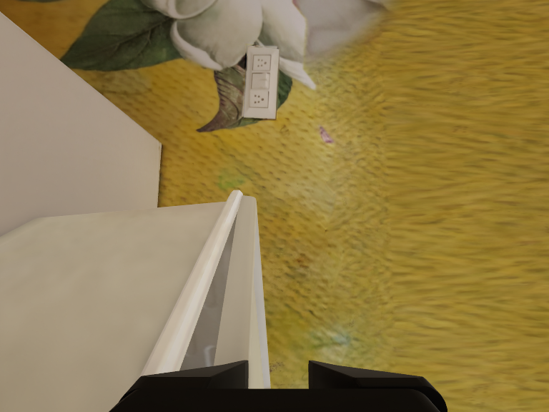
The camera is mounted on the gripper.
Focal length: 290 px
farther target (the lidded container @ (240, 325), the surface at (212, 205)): surface at (212, 205)
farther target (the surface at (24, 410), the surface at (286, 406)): surface at (24, 410)
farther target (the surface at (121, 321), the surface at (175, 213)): surface at (175, 213)
